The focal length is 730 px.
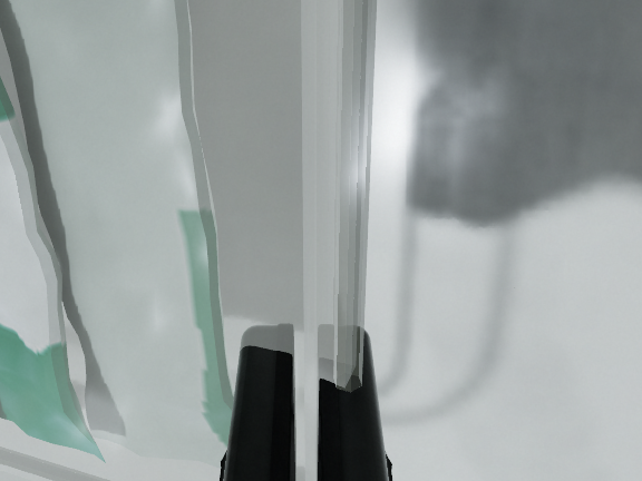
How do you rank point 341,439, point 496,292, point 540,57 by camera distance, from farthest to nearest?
point 496,292 → point 540,57 → point 341,439

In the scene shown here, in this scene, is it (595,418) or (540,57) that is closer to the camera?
(540,57)

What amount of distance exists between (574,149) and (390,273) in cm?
3.9

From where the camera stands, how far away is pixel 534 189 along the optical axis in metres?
0.12

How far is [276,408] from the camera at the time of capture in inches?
2.98

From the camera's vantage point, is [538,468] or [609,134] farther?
[538,468]

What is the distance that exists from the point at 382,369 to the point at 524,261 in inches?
1.49

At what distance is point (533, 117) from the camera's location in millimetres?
111

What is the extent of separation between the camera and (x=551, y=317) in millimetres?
126

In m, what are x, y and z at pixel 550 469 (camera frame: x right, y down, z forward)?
(0.044, 0.044, 0.142)

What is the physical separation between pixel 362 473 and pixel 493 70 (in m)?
0.07

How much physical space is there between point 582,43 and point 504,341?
0.177 feet

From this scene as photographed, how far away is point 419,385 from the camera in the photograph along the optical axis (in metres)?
0.14

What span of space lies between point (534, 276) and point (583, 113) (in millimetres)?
29

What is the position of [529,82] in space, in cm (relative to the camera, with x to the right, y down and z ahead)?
(3.1, -2.3, 10.9)

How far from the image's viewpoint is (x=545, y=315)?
0.13 m

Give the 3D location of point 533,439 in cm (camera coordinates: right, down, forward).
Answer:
(4.0, 3.8, 14.0)

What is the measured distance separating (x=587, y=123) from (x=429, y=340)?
0.05 metres

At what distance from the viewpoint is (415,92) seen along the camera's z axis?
0.380 ft

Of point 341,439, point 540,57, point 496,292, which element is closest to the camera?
point 341,439

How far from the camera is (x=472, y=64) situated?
0.11 metres

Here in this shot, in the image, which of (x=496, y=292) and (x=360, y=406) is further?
(x=496, y=292)

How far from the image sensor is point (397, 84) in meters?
0.12
